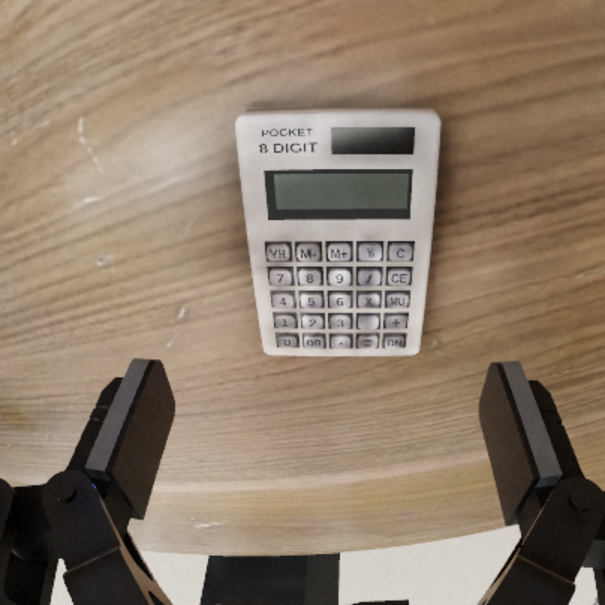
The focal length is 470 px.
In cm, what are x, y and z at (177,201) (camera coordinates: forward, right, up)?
(14.2, -4.0, 3.1)

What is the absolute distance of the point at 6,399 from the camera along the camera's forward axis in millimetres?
225

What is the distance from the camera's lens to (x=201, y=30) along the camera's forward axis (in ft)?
0.359

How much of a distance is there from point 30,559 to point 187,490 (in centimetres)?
17.4

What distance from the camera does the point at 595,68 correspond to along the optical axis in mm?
103

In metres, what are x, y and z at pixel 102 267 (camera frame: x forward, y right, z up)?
(0.161, -0.073, 0.011)

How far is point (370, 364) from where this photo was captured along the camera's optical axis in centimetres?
17.7

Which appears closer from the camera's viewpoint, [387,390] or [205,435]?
[387,390]

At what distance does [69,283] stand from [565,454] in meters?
0.172

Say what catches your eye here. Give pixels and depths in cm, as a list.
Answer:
- calculator (325,232): 13.5 cm

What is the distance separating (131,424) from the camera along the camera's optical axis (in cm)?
10.0

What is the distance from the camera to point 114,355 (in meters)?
0.189

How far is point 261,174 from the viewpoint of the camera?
12.5cm

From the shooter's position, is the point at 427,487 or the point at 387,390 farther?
the point at 427,487

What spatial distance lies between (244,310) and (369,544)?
0.673ft

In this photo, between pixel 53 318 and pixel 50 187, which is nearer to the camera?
pixel 50 187

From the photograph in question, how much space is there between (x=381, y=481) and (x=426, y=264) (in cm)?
13.9

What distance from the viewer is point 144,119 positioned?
126mm
